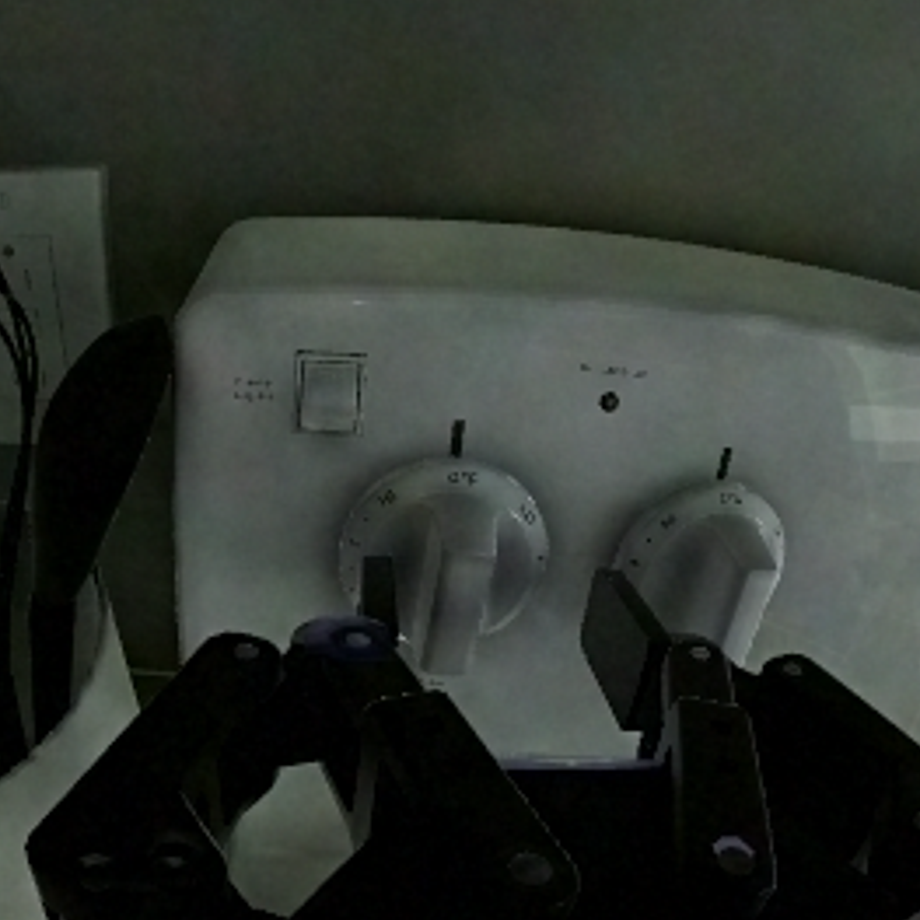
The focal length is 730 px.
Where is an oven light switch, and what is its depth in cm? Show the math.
Position in the image: (334, 390)
Opposite edges: (330, 363), (330, 430)
Apparent size = 430 - 363 = 67 px
True size ≈ 1.5 cm
Depth = focal length · true size / apparent size = 730 · 1.5 / 67 = 16.3 cm
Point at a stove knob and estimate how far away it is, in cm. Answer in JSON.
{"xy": [484, 526], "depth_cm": 15.9}
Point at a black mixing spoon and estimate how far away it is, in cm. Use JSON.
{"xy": [71, 536], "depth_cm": 17.5}
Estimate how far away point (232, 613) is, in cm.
19.4
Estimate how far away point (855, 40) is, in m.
0.177
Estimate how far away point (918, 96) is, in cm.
18.6
